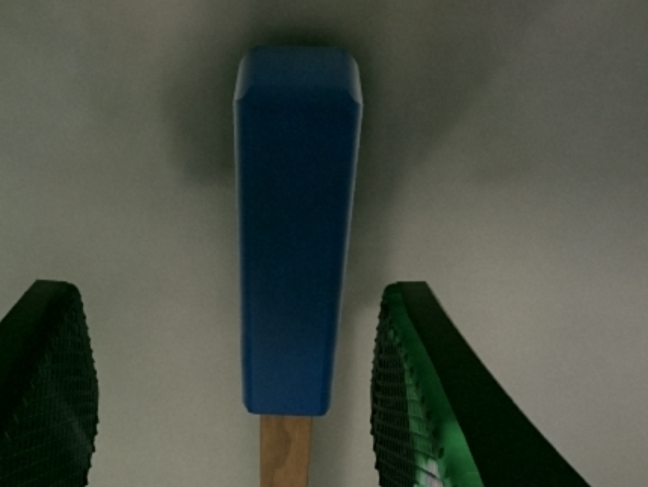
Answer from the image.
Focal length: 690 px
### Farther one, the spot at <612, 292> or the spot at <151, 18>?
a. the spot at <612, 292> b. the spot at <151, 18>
a.

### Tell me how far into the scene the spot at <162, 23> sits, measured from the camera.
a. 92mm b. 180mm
a.

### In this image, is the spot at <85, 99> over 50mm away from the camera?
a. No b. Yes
b.

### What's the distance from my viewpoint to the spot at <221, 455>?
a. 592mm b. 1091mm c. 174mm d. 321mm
c.

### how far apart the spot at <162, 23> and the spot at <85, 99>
18mm

